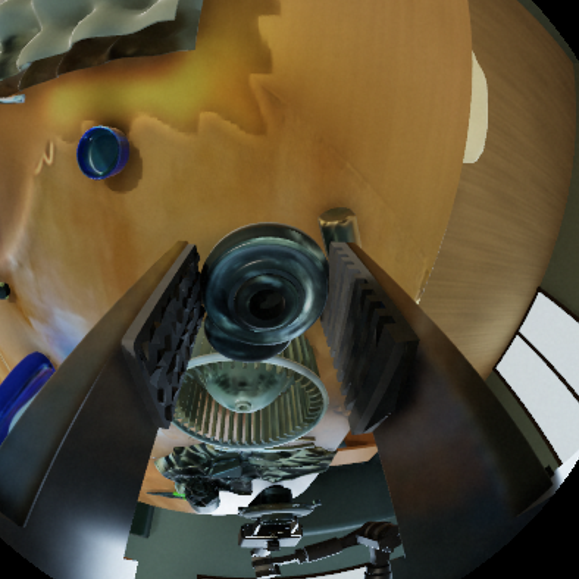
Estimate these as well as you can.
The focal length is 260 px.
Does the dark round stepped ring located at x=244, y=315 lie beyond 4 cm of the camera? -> Yes
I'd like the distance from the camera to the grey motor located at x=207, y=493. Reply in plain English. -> It's about 36.9 cm away.
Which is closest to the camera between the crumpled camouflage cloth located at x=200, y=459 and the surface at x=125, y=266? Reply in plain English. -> The surface at x=125, y=266 is nearer.
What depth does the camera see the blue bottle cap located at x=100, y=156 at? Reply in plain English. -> 13.7 cm, roughly.
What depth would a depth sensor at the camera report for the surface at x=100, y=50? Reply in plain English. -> Looks like 9.3 cm.
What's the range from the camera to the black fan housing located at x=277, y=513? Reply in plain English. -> It's 40.8 cm away.
